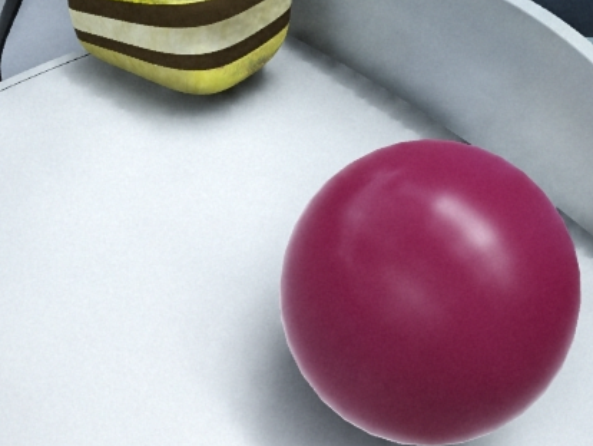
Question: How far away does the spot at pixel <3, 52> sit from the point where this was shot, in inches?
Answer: 9.7 inches

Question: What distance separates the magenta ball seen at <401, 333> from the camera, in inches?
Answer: 2.3 inches

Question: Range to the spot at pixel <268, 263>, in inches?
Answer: 4.7 inches

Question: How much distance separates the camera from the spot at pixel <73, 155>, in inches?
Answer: 5.8 inches

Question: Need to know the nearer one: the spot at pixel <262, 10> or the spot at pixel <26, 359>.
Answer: the spot at pixel <26, 359>

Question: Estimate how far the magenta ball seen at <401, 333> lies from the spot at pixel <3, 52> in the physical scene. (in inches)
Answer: 11.1 inches

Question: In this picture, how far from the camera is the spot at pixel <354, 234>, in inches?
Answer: 2.5 inches

